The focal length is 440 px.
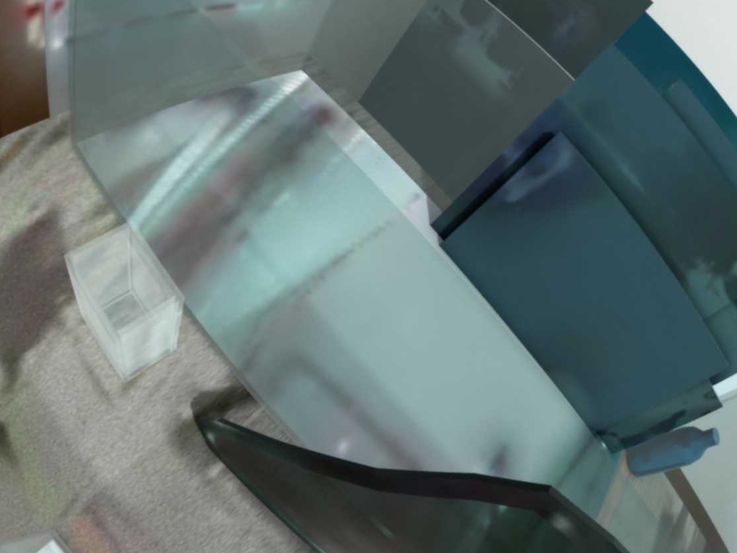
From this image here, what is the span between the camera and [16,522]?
197 mm

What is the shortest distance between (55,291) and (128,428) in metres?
0.125

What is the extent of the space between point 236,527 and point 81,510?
0.371 feet

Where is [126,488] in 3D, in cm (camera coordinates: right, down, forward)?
(-17.0, 14.8, 24.9)

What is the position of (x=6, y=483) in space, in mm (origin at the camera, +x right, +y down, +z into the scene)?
(-251, 143, 206)

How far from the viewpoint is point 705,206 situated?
12.46 inches

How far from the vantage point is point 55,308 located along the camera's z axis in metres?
0.282

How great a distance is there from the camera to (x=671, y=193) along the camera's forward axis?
0.333 m

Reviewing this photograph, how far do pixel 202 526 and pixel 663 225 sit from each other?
0.466m

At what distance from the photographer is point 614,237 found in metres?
0.373

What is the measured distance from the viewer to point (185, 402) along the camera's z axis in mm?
300

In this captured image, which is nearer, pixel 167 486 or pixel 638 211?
pixel 167 486

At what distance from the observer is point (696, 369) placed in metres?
0.362

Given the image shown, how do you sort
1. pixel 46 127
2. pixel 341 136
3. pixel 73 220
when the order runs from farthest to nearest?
pixel 341 136, pixel 46 127, pixel 73 220

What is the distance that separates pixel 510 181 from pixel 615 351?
0.214m

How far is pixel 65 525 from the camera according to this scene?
0.215m

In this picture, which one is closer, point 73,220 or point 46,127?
point 73,220
